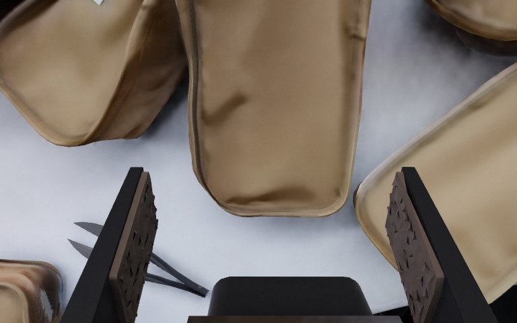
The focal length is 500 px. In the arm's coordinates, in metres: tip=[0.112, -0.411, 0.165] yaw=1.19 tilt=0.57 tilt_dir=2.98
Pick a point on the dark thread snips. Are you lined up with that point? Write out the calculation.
Dark thread snips: pixel (159, 262)
Going straight down, the gripper lands at: (292, 174)
Offset right in the picture ≈ -0.092 m
Offset up in the picture ≈ -0.064 m
Picture right, in the arm's axes = (cos(yaw), sin(yaw)) = (cos(1.19), sin(1.19)) = (0.372, 0.928)
Picture up, in the arm's axes = (-sin(yaw), cos(yaw)) = (-0.928, 0.372)
Move = offset right × picture right + offset up × picture up = -0.092 × (0.372, 0.928) + (-0.064) × (-0.928, 0.372) = (0.025, -0.109) m
New position = tip + move = (0.112, -0.411) + (0.025, -0.109) = (0.137, -0.520) m
Distance to move = √(0.025² + (-0.109)²) = 0.112 m
Lined up (within 0.02 m)? 0.112 ≥ 0.02, so no
